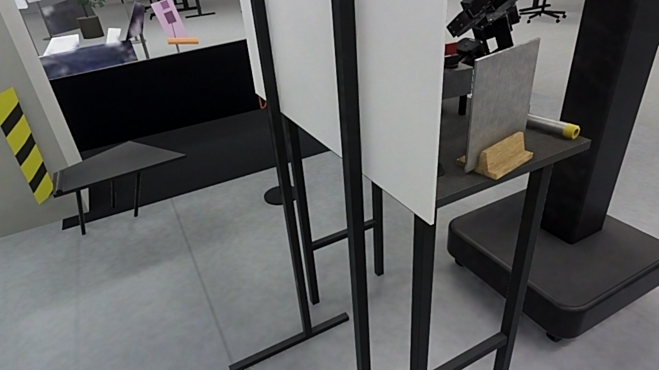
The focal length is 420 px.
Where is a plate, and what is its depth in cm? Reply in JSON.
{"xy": [499, 121], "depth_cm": 71.1}
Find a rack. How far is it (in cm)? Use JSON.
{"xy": [496, 161], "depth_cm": 71.2}
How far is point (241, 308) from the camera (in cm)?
164.7
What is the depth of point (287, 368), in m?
1.399
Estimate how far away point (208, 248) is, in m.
1.993
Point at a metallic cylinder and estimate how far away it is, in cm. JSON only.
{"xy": [553, 126], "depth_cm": 81.8}
